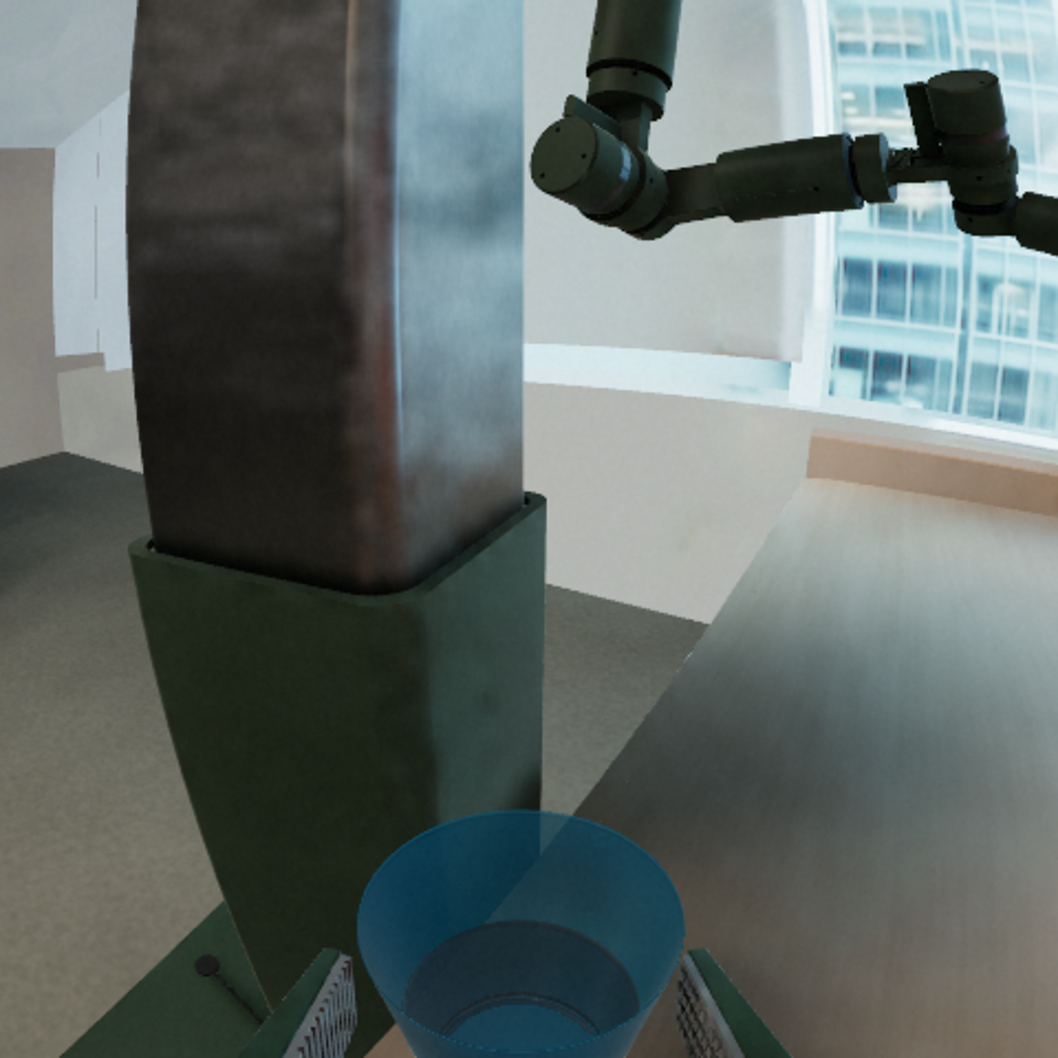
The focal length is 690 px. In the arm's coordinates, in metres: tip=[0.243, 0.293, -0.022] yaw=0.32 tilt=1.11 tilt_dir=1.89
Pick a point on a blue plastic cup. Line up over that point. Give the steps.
Blue plastic cup: pixel (580, 953)
Going straight down, the gripper lands at: (515, 991)
Offset right in the image ≈ 0.019 m
Offset up in the image ≈ 0.014 m
Image right, in the arm's axes = (cos(yaw), sin(yaw)) = (cos(0.32), sin(0.32)) = (0.949, 0.315)
Image up, in the arm's axes = (-sin(yaw), cos(yaw)) = (-0.315, 0.949)
Move = offset right · image right + offset up · image up = 0.019 · (0.949, 0.315) + 0.014 · (-0.315, 0.949) = (0.014, 0.019) m
Goal = tip + move = (0.243, 0.293) + (0.014, 0.019) = (0.257, 0.312) m
Distance to move = √(0.014² + 0.019²) = 0.024 m
Already lined up (within 0.02 m)? 0.024 ≥ 0.02, so no
